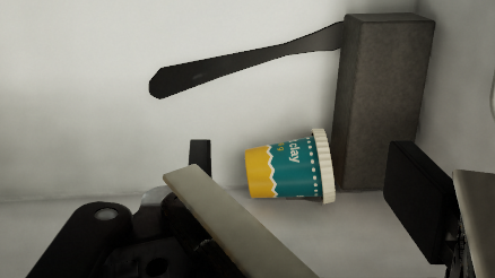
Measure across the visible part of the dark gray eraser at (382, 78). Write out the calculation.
Real size: about 12.3 cm
Opposite edges: (371, 188), (390, 12)
Size in the image = sqrt((390 - 371)^2 + (188 - 12)^2) = 177 px
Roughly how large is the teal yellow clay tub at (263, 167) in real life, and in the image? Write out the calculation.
Real size: about 4.9 cm
Opposite edges: (247, 177), (319, 166)
Size in the image = sqrt((319 - 247)^2 + (177 - 166)^2) = 73 px
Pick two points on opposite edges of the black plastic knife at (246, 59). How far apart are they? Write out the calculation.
Real size: about 14.0 cm
Opposite edges: (148, 87), (342, 32)
Size in the image = sqrt((342 - 148)^2 + (87 - 32)^2) = 202 px
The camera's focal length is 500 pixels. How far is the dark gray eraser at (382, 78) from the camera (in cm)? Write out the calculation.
Depth = focal length * real size / size in the image = 500 * 12.3 / 177 = 34.7 cm
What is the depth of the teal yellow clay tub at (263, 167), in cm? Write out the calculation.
Depth = focal length * real size / size in the image = 500 * 4.9 / 73 = 33.6 cm
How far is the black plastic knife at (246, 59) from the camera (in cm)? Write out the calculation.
Depth = focal length * real size / size in the image = 500 * 14.0 / 202 = 34.7 cm
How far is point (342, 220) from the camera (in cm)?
33.5
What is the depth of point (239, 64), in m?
0.345
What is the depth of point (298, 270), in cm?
8.3
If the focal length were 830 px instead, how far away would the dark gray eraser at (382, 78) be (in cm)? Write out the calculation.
Depth = focal length * real size / size in the image = 830 * 12.3 / 177 = 57.7 cm
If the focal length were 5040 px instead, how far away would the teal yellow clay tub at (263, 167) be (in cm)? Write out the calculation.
Depth = focal length * real size / size in the image = 5040 * 4.9 / 73 = 338.3 cm
